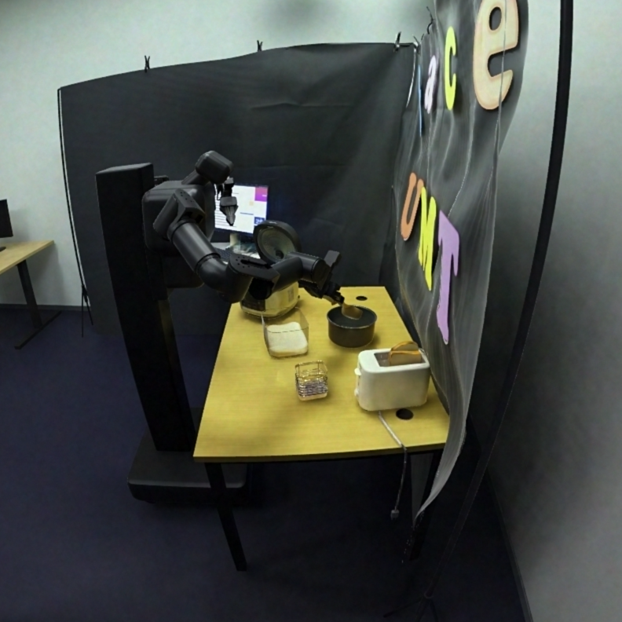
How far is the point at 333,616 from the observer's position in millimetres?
1275

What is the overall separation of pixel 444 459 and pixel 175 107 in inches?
99.94

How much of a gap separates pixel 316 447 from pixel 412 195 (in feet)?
4.016

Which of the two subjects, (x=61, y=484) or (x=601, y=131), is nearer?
(x=601, y=131)

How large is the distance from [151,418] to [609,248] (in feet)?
6.094

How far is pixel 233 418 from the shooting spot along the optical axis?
1.270 metres

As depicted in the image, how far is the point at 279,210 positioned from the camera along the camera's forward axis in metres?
2.672

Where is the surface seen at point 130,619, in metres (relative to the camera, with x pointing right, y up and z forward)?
(-0.734, -1.190, 1.206)

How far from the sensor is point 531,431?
4.745 feet

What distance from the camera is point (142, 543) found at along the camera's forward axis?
154.9cm

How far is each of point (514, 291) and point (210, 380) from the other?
1940mm

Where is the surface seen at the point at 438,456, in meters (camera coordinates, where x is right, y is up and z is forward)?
(0.393, -0.454, 1.193)

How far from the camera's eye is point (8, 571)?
1.277 m

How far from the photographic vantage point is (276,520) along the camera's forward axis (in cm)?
170.7

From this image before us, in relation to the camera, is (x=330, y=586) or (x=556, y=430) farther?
(x=330, y=586)

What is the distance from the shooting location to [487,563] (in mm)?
1424
